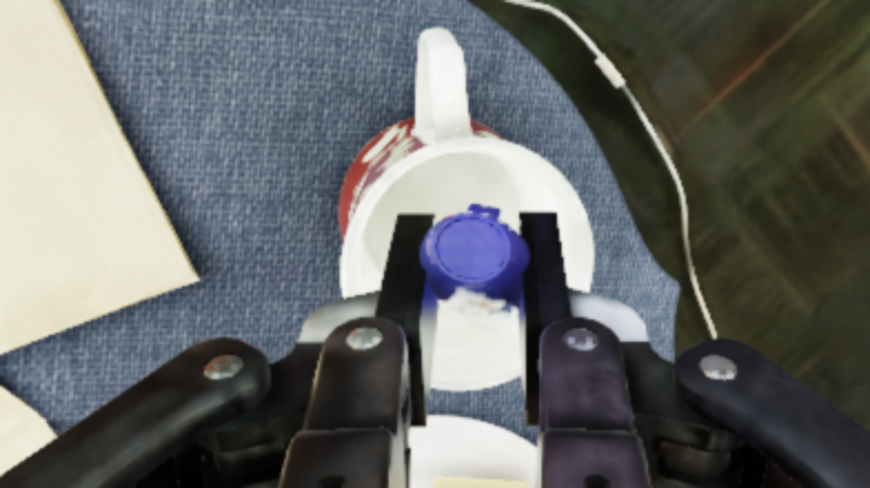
fingers to the beige paper at (1, 209) forward along the gripper's axis (mm):
140
the beige paper at (1, 209) horizontal offset from tool tip (mm):
left 198
